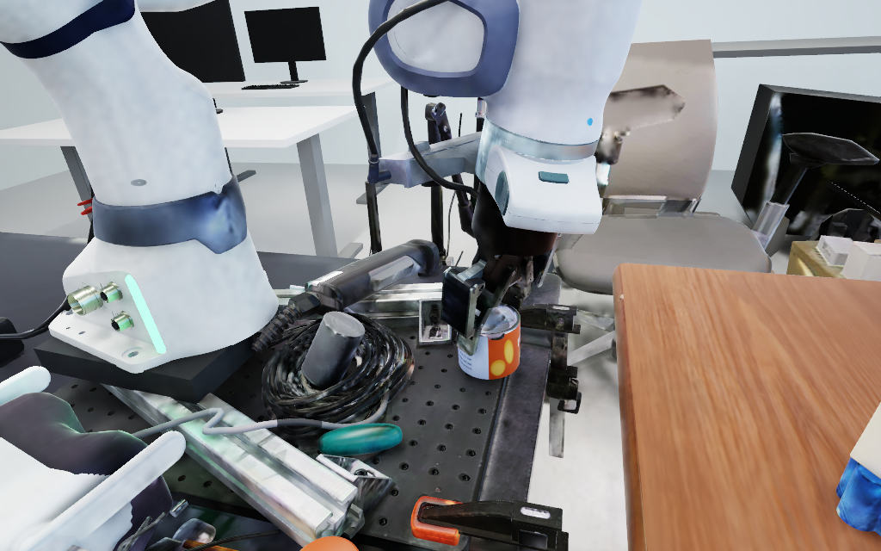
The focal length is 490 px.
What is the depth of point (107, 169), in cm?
38.2
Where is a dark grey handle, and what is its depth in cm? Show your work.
Pixel: (367, 275)
Opposite edges: (332, 272), (349, 306)
Size in the image = √((349 - 332)² + (306 - 272)²) = 38 px
Real size ≈ 4.3 cm
Depth = focal length · real size / size in the image = 490 · 4.3 / 38 = 55.4 cm
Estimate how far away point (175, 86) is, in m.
0.377
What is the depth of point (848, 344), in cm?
46.2
